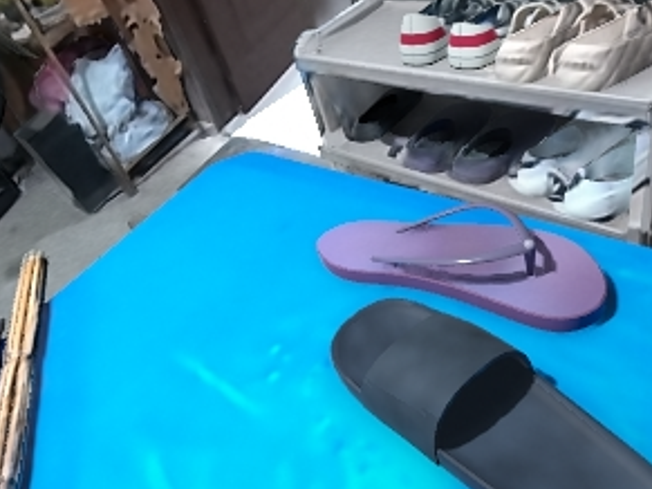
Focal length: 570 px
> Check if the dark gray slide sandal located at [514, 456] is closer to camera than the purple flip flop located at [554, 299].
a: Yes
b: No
a: Yes
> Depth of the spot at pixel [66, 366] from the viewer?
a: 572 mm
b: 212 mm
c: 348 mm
a: 572 mm
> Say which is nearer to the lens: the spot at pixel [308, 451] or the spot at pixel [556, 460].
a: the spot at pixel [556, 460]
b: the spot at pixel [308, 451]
a: the spot at pixel [556, 460]
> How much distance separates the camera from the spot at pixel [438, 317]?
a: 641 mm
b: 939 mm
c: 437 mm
c: 437 mm
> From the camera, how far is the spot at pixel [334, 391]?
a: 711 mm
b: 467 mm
b: 467 mm
